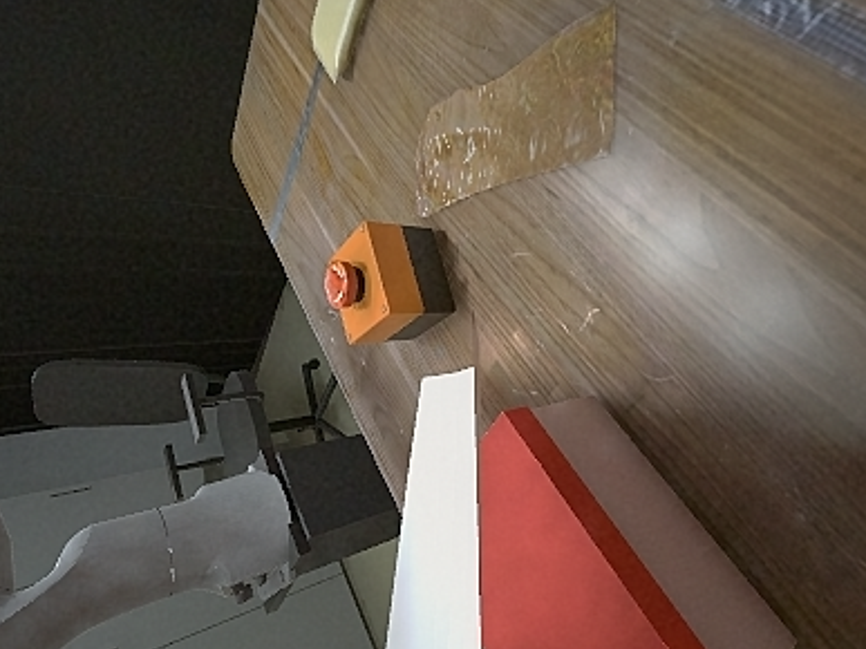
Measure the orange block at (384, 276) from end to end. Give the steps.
Physical size ≈ 10.5 cm
Edge pixels: (368, 222), (403, 340)
Apparent size = √((403 - 368)² + (340 - 222)²) = 123 px
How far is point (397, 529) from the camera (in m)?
0.841
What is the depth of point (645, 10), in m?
0.271
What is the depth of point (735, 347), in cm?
25.0
